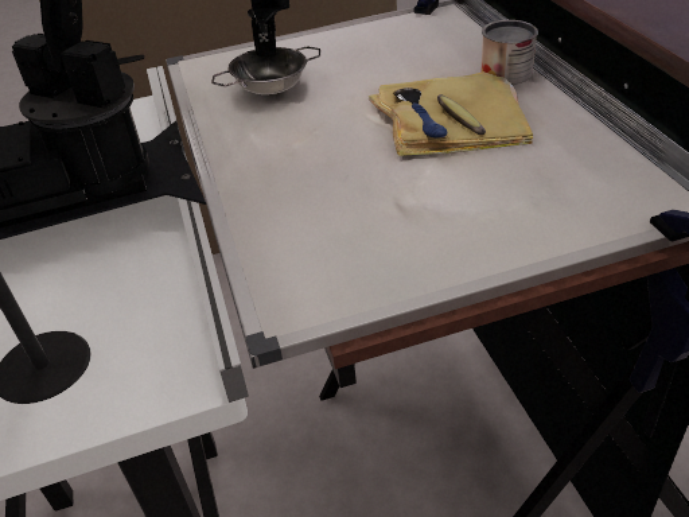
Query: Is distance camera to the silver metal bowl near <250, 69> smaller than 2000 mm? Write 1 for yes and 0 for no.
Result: 1
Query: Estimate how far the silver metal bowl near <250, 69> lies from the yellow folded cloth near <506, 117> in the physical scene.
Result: ~343 mm
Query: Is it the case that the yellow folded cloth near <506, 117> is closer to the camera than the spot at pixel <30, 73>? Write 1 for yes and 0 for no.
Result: 0
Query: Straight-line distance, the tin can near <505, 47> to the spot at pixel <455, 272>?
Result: ~354 mm
